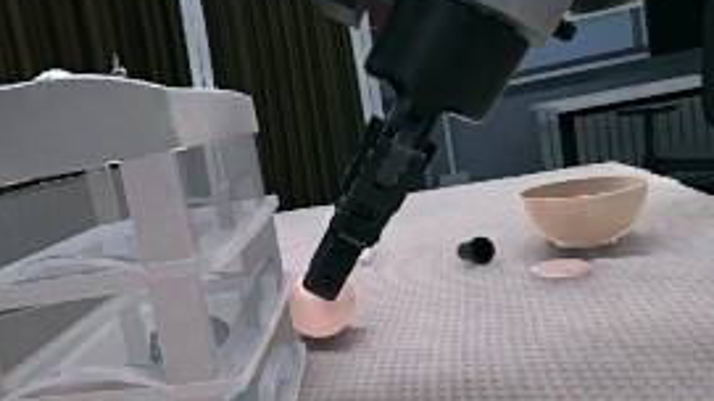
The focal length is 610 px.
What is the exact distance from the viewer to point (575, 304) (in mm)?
536

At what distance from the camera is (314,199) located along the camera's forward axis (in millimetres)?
1546

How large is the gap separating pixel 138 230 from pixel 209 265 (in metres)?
0.038

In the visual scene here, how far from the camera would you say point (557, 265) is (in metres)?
0.629

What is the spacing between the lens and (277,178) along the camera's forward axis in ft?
4.695

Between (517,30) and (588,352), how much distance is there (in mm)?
222

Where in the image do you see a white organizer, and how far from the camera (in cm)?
(104,391), 28.3 cm

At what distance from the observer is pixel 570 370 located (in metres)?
0.418

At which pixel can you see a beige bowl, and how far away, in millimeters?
(567,215), 664 millimeters

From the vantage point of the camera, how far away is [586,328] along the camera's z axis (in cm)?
48.5

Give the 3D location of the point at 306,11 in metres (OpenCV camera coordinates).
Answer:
(-0.146, -0.464, 1.542)

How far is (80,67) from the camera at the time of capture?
43.32 inches

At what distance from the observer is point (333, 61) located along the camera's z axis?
162.8 cm

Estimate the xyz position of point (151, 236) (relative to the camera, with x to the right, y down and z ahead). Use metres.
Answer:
(-0.099, 0.017, 0.272)
